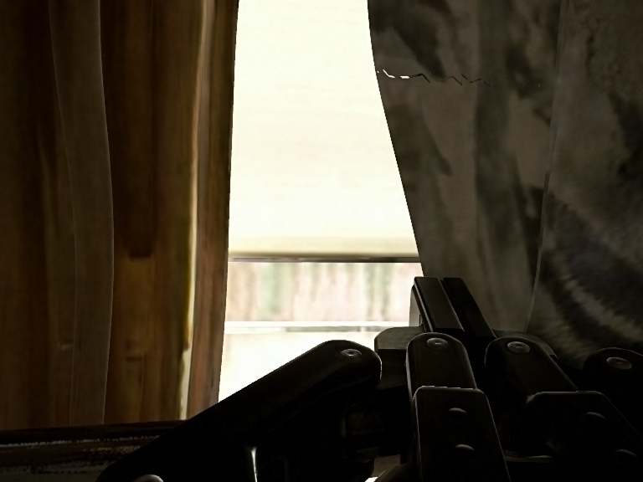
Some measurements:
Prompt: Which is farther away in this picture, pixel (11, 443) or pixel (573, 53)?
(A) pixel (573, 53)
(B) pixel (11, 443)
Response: B

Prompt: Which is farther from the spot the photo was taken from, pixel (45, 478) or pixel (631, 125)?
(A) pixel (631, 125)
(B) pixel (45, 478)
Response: B

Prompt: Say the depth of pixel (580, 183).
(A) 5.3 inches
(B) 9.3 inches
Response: A

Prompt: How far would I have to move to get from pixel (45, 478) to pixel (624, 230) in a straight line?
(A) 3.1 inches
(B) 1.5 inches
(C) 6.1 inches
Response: C

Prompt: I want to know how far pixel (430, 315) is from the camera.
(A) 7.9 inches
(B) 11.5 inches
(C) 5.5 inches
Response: C

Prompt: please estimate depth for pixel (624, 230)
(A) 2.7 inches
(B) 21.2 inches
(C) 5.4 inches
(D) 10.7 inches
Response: C

